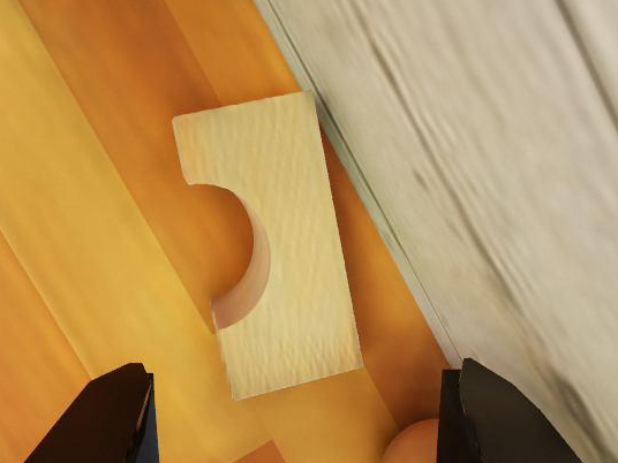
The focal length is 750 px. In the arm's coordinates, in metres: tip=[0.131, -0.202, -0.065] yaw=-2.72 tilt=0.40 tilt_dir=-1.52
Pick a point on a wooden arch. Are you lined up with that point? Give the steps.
Wooden arch: at (277, 146)
Going straight down, the gripper lands at: (281, 369)
Offset right in the picture ≈ -0.001 m
Offset up in the picture ≈ 0.047 m
Picture right, in the arm's axes = (cos(yaw), sin(yaw)) = (cos(-2.72), sin(-2.72)) = (-0.912, -0.409)
Picture up, in the arm's axes = (-sin(yaw), cos(yaw)) = (0.409, -0.912)
Move = offset right · picture right + offset up · picture up = -0.001 · (-0.912, -0.409) + 0.047 · (0.409, -0.912) = (0.020, -0.042) m
New position = tip + move = (0.131, -0.202) + (0.020, -0.042) = (0.151, -0.244) m
Distance to move = √(0.020² + (-0.042)²) = 0.047 m
Lined up (within 0.02 m)? 0.047 ≥ 0.02, so no
